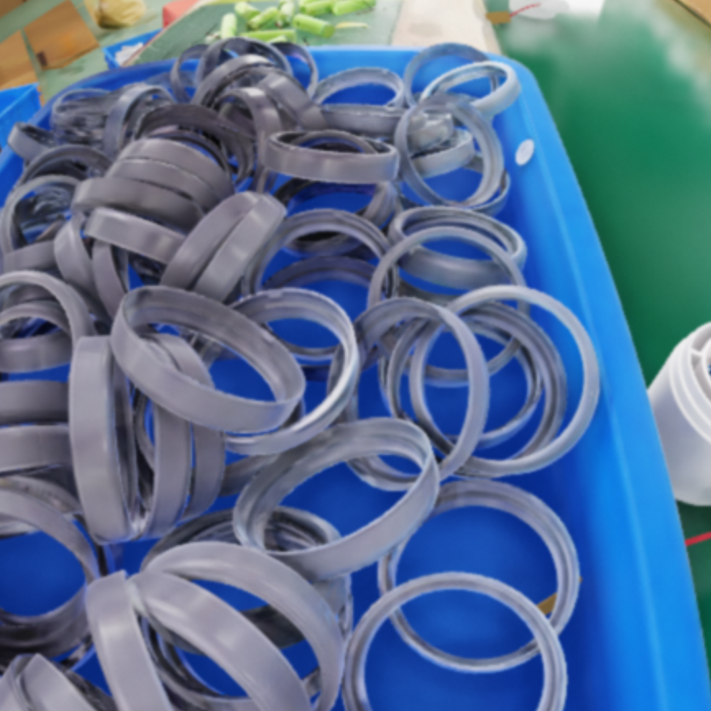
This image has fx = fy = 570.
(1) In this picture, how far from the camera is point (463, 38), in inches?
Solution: 18.7
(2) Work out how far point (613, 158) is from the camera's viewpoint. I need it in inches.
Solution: 13.7
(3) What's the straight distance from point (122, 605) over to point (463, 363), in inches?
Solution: 5.9
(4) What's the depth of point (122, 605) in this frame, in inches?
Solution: 4.3
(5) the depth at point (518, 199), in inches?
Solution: 10.7
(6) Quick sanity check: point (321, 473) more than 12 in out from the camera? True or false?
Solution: false
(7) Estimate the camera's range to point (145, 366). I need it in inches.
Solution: 5.2
